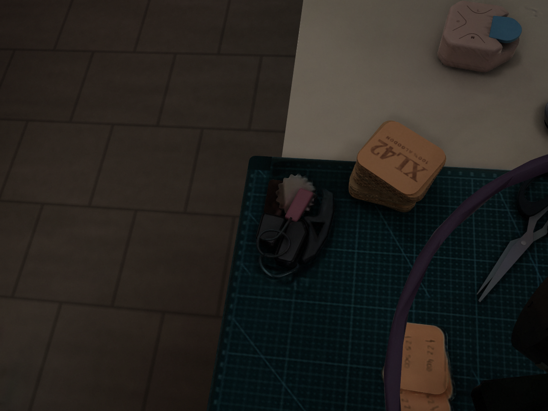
Prompt: is the camera less than 33 cm away from the stack tan tags at (394, 160)
(Y/N)
Response: N

Prompt: Quick one: depth of the black handled scissors at (538, 207) in centimetres? Digits only.
Response: 50.6

Prompt: Is point (412, 341) less than 70 cm away from where the picture was taken? (Y/N)
Response: Y

Prompt: How far does the black handled scissors at (538, 207) sit from the stack tan tags at (394, 160) in centimetres? Digits only.
Response: 13.6

Prompt: What depth would a depth sensor at the camera report for the keychain at (291, 193) in centimetres? Digits only.
Response: 53.7

Prompt: Which of point (517, 33) or point (278, 401) is the shorter distance from the camera?
Response: point (278, 401)

